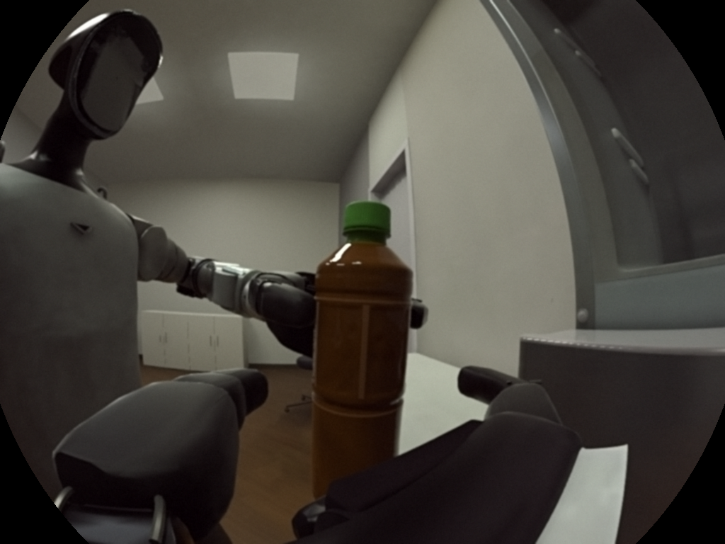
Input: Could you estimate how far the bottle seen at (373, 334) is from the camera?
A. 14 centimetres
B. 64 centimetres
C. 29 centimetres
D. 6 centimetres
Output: A
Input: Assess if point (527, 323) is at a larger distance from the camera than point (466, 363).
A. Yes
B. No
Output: B
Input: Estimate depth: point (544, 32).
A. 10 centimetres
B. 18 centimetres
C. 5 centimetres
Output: B
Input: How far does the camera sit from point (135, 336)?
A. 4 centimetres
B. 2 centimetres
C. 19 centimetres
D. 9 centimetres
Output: C
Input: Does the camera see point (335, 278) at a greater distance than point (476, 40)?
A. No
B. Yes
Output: A
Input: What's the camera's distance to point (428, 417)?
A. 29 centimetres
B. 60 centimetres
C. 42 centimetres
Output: B
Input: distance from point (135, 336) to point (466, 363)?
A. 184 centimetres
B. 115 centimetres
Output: B
